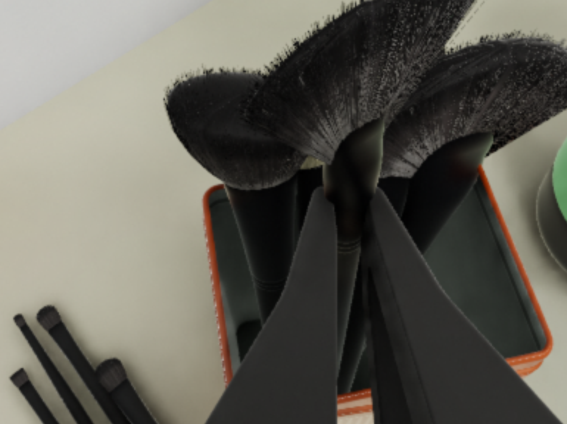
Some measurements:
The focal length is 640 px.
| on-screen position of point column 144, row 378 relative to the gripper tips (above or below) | below |
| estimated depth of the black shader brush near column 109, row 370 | 28 centimeters |
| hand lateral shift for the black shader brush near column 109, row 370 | left 9 centimeters |
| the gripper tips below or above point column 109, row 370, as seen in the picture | above |
